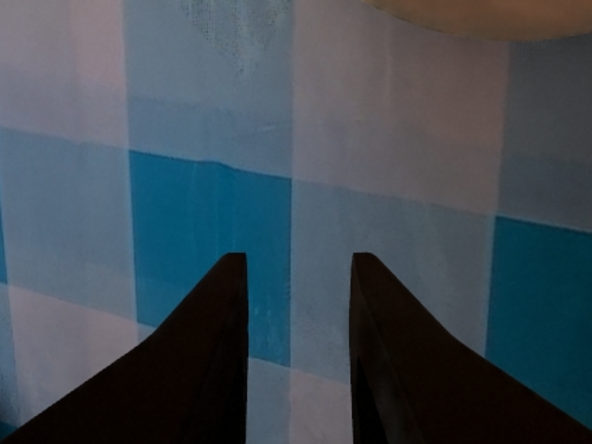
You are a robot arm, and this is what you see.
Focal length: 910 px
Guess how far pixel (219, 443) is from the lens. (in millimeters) It's 112mm away.
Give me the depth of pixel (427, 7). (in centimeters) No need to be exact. I'd say 16cm.
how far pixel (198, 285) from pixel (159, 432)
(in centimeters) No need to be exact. Just about 4cm.
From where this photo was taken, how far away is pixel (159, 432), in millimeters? About 71mm.
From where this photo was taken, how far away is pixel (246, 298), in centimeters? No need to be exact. Approximately 12cm.
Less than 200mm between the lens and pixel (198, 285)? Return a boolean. true
